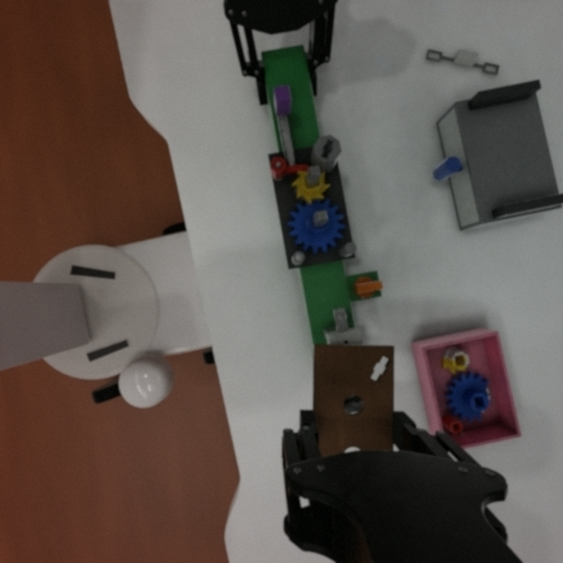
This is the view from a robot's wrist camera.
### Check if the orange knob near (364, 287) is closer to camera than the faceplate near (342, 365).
No.

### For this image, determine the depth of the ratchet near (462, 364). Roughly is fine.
28 centimetres.

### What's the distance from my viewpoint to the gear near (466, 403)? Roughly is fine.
28 centimetres.

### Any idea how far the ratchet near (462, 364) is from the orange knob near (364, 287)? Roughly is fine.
13 centimetres.

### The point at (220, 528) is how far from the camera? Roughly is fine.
102 centimetres.

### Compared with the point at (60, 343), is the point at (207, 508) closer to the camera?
No.

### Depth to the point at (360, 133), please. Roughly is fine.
31 centimetres.

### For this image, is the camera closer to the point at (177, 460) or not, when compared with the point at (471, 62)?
No.

